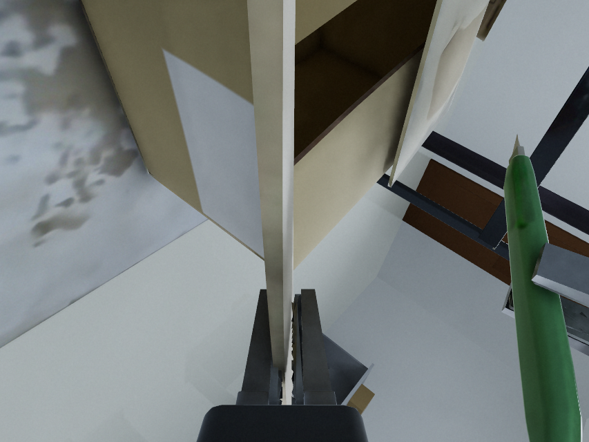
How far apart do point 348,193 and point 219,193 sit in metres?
0.094

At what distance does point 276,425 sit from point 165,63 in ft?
0.739

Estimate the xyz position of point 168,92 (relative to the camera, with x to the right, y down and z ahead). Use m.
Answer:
(-0.074, -0.075, 0.264)

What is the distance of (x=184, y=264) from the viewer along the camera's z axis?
6.396 feet

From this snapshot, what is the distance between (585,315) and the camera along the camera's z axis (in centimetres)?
18.4

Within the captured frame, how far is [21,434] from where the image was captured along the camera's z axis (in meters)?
1.674

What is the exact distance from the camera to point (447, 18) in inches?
10.58

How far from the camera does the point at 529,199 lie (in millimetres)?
194

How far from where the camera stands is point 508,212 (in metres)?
0.204

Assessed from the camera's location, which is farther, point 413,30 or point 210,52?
point 413,30

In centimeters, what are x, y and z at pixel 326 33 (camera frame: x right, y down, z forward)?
(3.2, -19.2, 46.3)

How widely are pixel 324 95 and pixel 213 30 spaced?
0.255 metres

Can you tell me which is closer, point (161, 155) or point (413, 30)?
point (161, 155)

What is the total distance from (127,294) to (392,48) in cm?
156.2

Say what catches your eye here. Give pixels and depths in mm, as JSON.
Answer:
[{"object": "green cutter", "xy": [538, 381], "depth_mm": 154}]

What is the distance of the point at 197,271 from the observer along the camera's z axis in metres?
2.074

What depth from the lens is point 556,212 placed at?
124.2 centimetres

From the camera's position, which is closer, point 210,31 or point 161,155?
point 210,31
